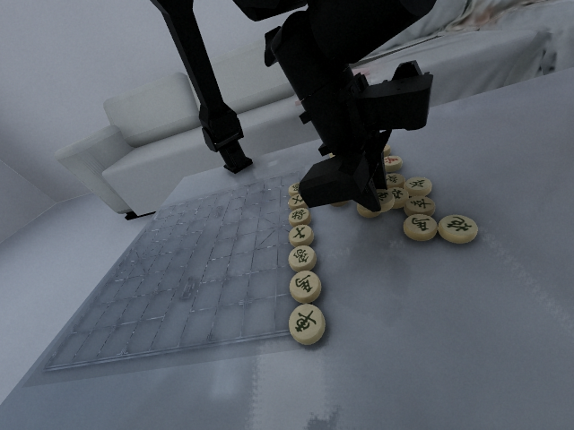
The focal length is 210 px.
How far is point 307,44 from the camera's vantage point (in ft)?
0.57

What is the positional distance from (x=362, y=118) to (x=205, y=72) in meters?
0.36

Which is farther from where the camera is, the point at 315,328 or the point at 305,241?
the point at 305,241

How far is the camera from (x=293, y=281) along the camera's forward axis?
24.1 cm

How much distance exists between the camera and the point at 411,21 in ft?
0.40

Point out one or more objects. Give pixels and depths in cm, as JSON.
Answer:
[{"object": "translucent chess mat", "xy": [138, 319], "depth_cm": 29.3}]

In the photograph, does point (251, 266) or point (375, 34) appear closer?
point (375, 34)

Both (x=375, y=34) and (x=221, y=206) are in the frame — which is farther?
(x=221, y=206)

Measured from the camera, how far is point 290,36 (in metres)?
0.18

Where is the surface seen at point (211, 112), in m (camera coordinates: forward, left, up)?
(0.449, 0.160, 0.218)

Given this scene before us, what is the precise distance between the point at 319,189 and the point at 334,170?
0.02 metres

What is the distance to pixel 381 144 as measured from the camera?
24.5 cm

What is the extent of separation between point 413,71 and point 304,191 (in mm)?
150

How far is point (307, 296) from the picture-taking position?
0.22 metres

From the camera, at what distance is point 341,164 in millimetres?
172

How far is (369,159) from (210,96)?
35.3 cm

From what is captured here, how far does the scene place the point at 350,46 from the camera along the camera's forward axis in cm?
14.5

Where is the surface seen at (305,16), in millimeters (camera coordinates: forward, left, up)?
(162, -15, 155)
